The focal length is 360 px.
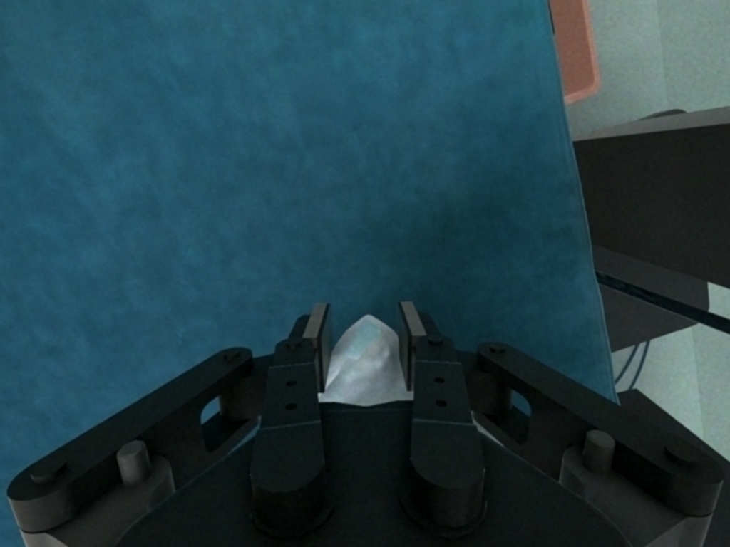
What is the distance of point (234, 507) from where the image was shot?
2.38 inches

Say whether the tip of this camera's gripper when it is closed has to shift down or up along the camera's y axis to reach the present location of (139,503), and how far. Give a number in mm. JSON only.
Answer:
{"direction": "down", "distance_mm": 20}

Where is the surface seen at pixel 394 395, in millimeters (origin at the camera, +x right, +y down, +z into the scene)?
(12, 51, 149)

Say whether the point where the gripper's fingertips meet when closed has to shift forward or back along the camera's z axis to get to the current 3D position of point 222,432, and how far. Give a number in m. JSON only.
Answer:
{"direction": "back", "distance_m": 0.050}

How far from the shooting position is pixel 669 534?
2.47 inches

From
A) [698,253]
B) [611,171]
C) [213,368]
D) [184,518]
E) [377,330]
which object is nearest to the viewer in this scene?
[184,518]

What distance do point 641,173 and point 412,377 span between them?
40.1cm

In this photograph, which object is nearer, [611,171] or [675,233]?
[675,233]

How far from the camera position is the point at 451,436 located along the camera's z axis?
0.210ft

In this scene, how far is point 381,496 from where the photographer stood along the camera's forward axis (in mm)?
62

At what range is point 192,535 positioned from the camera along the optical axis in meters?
0.056

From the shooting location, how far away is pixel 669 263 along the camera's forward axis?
1.217ft

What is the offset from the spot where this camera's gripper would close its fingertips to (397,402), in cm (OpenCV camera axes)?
(0.8, 0.8, -6.6)

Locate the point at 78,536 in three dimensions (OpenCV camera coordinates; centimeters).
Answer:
(-5.0, 4.6, 6.3)

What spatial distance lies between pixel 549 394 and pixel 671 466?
0.082 feet

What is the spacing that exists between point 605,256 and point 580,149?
0.530 meters

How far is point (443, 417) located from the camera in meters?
0.073

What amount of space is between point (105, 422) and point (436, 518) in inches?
2.93

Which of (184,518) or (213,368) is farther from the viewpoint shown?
(213,368)

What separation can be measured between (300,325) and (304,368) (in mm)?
53

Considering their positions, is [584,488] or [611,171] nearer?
[584,488]

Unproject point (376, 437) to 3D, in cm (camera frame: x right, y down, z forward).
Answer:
(0.2, 3.5, 7.6)

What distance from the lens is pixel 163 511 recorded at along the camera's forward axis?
0.060 meters

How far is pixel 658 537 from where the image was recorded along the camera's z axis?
0.061 metres

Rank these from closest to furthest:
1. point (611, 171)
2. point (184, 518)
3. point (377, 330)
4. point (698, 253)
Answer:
point (184, 518) < point (377, 330) < point (698, 253) < point (611, 171)

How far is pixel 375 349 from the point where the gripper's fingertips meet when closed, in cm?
1.1
